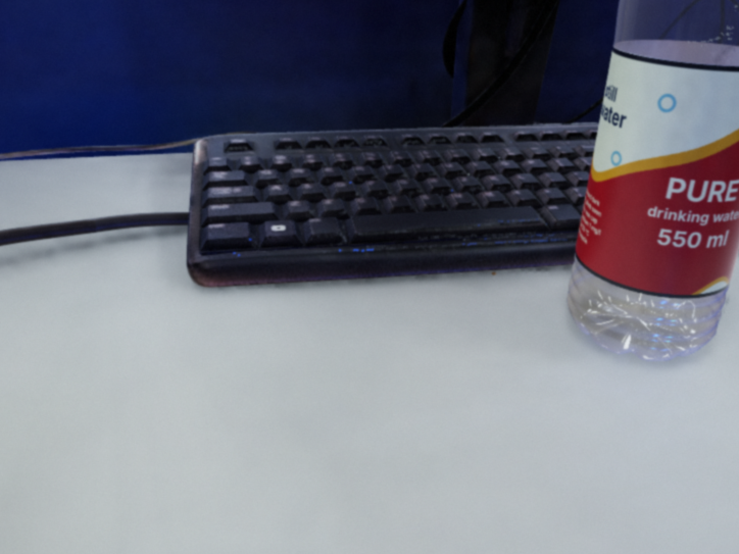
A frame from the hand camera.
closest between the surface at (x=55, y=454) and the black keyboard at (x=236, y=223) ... the surface at (x=55, y=454)
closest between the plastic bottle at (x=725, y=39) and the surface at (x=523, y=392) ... the plastic bottle at (x=725, y=39)
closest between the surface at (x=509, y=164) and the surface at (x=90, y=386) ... the surface at (x=90, y=386)
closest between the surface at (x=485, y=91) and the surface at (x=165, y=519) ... the surface at (x=165, y=519)
